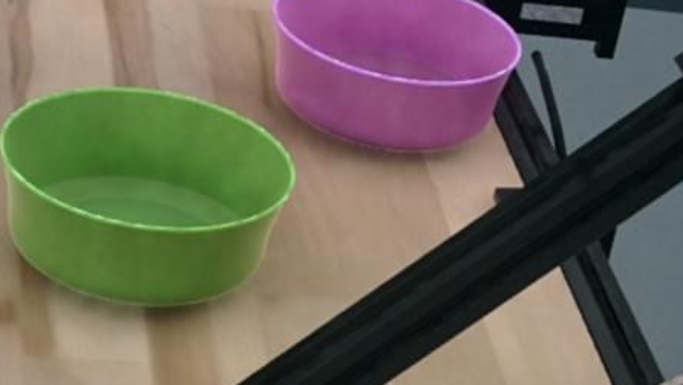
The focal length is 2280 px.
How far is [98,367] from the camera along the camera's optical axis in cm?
85.1

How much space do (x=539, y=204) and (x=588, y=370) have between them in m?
0.24

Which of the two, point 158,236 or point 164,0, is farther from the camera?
point 164,0

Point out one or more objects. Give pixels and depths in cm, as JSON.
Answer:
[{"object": "green bowl", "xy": [89, 163], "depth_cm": 95.9}, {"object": "purple bowl", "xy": [406, 42], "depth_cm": 112.1}]

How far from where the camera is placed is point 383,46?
3.684 feet

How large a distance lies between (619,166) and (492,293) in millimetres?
55

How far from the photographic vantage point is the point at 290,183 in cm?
90.8

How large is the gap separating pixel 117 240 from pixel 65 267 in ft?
0.10

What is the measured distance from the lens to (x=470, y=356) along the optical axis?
90.3cm

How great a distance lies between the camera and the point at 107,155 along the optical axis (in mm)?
961

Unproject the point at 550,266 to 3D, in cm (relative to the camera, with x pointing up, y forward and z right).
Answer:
(-2.2, 68.9, 6.3)

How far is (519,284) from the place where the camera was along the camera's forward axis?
691 millimetres

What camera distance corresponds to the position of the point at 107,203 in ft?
3.13

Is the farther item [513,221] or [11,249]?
[11,249]

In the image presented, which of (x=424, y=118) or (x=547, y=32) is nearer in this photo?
(x=424, y=118)

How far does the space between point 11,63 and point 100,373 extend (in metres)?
0.26

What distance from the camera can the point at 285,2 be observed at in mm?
1078

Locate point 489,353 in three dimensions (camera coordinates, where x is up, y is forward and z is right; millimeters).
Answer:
(-64, 907, 59)
